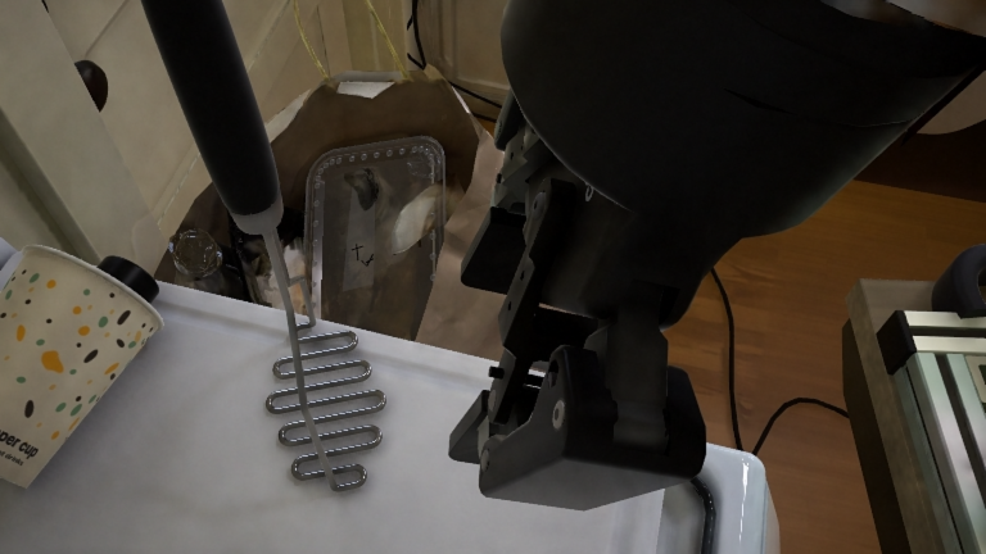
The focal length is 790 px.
true width of the clear round container seen at (193, 248): 1.5 inches
which farther the potato masher seen at (199, 40) vs the clear round container seen at (193, 248): the clear round container
line length the stove grate seen at (710, 525) to the potato masher seen at (199, 40): 15.2 inches
